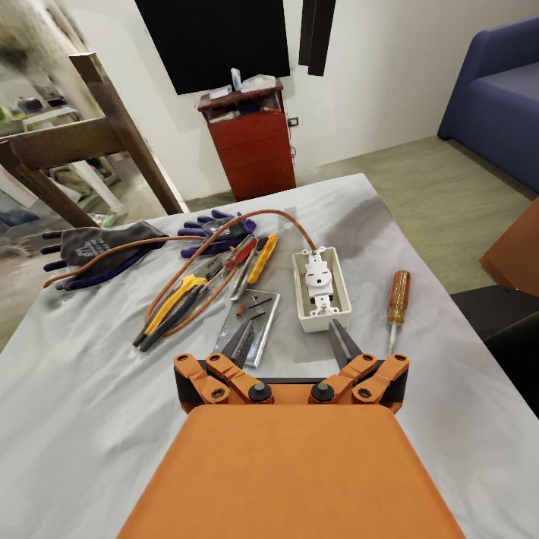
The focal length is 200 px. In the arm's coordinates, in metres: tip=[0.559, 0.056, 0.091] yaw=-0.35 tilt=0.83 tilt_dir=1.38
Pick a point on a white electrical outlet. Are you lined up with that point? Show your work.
White electrical outlet: pixel (317, 288)
Spot straight below the gripper: (300, 346)
Offset right in the picture ≈ 0.029 m
Offset up in the picture ≈ 0.053 m
Picture right, in the arm's axes = (cos(yaw), sin(yaw)) = (cos(-0.35), sin(-0.35)) = (0.939, -0.343)
Picture up, in the arm's axes = (-sin(yaw), cos(yaw)) = (0.343, 0.939)
Move = offset right · picture right + offset up · picture up = 0.029 · (0.939, -0.343) + 0.053 · (0.343, 0.939) = (0.045, 0.040) m
Target = tip + move = (0.559, 0.056) + (0.045, 0.040) = (0.604, 0.096) m
Distance to move = √(0.045² + 0.040²) = 0.060 m
Lined up (within 0.02 m)? 0.060 ≥ 0.02, so no
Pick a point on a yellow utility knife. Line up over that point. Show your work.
Yellow utility knife: pixel (251, 275)
Spot straight below the gripper: (300, 346)
Offset right in the picture ≈ -0.075 m
Offset up in the picture ≈ 0.115 m
Picture right, in the arm's axes = (cos(yaw), sin(yaw)) = (cos(-0.35), sin(-0.35)) = (0.939, -0.343)
Picture up, in the arm's axes = (-sin(yaw), cos(yaw)) = (0.343, 0.939)
Move = offset right · picture right + offset up · picture up = -0.075 · (0.939, -0.343) + 0.115 · (0.343, 0.939) = (-0.031, 0.134) m
Target = tip + move = (0.559, 0.056) + (-0.031, 0.134) = (0.528, 0.190) m
Distance to move = √((-0.031)² + 0.134²) = 0.138 m
Lined up before moving (within 0.02 m)? 0.138 ≥ 0.02, so no
